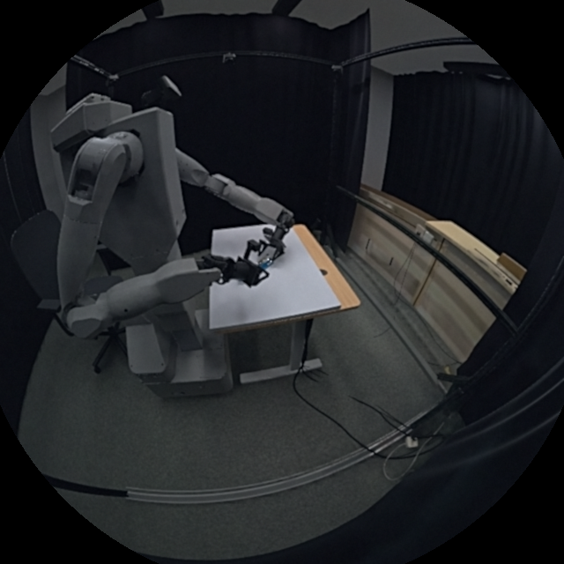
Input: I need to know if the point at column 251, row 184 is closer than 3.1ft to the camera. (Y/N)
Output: N
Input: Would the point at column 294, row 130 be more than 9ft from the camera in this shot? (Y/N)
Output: N
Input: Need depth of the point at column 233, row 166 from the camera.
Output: 6.3ft
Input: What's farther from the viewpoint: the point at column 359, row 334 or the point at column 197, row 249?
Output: The point at column 197, row 249
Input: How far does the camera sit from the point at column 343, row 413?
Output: 3.3ft
